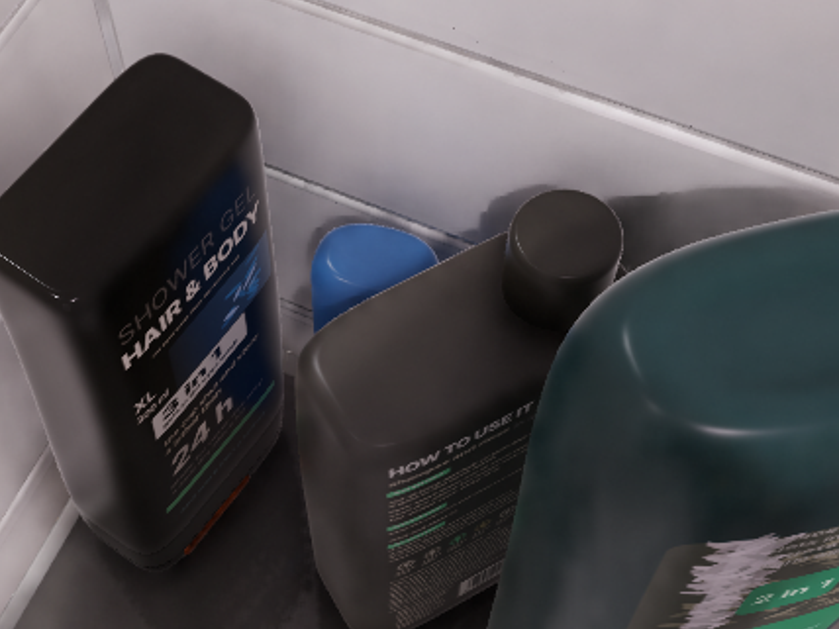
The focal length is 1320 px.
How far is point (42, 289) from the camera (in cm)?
27.9
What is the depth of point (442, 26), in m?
0.29
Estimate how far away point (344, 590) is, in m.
0.37
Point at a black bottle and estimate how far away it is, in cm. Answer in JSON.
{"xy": [112, 314], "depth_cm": 28.8}
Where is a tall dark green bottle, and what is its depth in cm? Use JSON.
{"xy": [714, 547], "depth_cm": 21.4}
